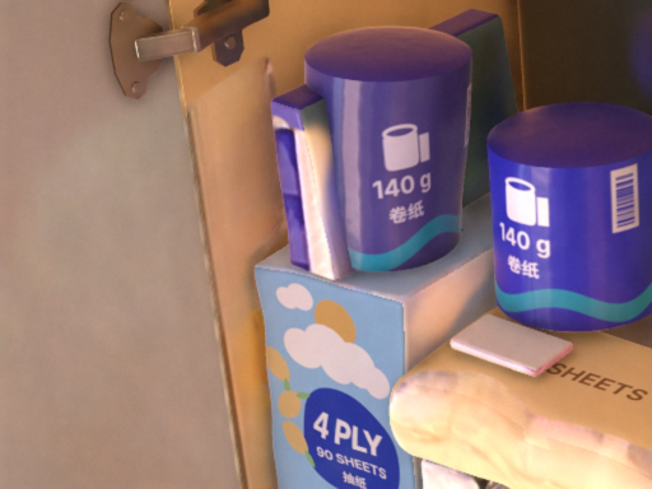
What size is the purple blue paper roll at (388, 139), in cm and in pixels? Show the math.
Real size ≈ 15.7 cm
Edge pixels: (388, 25), (388, 272)
Apparent size = 272 - 25 = 247 px
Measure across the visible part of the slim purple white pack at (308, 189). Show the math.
Real size ≈ 12.0 cm
Edge pixels: (291, 90), (324, 277)
Apparent size = √((324 - 291)² + (277 - 90)²) = 190 px
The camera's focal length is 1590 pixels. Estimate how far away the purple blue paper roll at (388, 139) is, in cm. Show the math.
Depth = focal length · real size / apparent size = 1590 · 15.7 / 247 = 101.1 cm
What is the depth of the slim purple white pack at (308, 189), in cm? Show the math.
Depth = focal length · real size / apparent size = 1590 · 12.0 / 190 = 100.4 cm
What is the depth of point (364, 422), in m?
1.023
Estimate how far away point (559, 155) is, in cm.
93.3
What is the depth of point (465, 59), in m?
0.976
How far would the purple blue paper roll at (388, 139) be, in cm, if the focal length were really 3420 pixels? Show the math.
Depth = focal length · real size / apparent size = 3420 · 15.7 / 247 = 217.4 cm
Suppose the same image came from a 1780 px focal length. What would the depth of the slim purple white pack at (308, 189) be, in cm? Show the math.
Depth = focal length · real size / apparent size = 1780 · 12.0 / 190 = 112.4 cm
